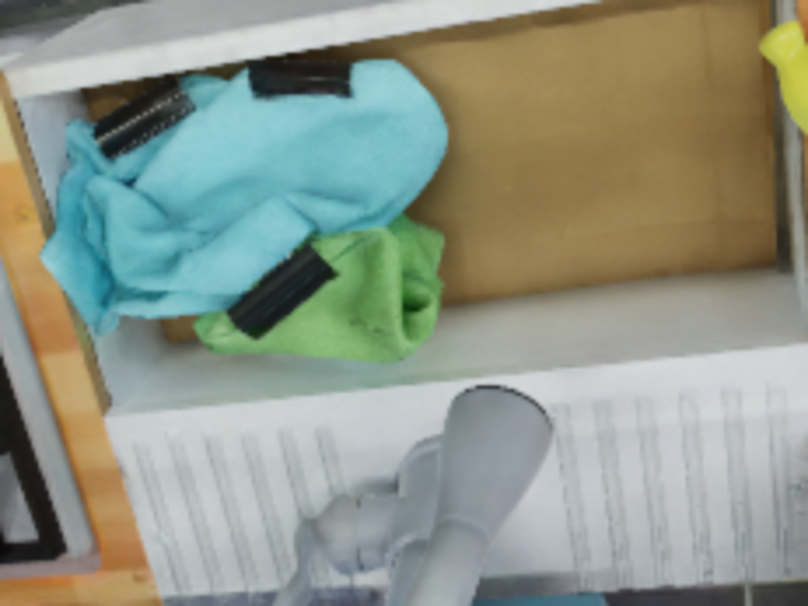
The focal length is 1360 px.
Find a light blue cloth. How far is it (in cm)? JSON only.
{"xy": [169, 225], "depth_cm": 63.8}
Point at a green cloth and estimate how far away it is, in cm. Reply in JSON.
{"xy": [323, 295], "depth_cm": 61.5}
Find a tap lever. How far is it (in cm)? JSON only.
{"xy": [341, 544], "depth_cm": 58.7}
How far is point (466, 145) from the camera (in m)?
0.64
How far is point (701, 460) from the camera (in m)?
0.60
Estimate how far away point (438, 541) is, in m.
0.43
